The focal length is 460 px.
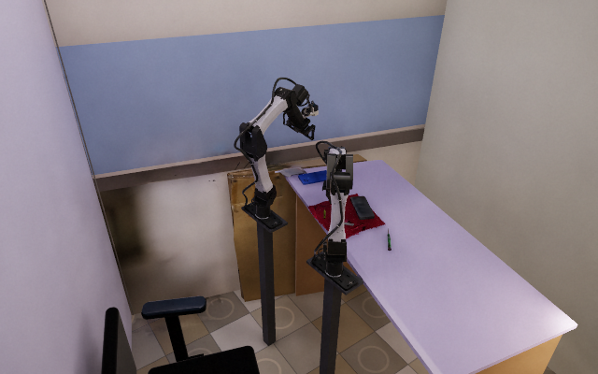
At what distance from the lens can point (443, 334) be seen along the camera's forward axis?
5.101 ft

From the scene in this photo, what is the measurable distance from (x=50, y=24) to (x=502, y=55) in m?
1.924

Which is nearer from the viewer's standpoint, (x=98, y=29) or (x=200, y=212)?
(x=98, y=29)

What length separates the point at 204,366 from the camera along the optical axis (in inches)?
74.03

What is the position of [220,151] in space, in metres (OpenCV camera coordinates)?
(-0.397, -0.176, 2.324)

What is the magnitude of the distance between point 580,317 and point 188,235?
2011 mm

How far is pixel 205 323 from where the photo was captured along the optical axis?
266.8 centimetres

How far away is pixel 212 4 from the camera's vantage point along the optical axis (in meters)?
1.940

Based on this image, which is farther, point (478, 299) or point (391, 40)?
point (391, 40)

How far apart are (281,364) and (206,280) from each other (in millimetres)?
674

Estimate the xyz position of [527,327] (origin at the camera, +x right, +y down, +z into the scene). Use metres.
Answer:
(0.782, 0.481, 1.580)

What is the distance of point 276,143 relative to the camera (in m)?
2.404

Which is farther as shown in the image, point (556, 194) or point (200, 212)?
point (200, 212)

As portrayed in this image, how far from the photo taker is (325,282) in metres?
1.819

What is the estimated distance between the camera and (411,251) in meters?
1.899

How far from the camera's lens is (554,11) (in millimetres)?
1872

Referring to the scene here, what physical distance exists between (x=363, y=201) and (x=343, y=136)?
1.642 ft
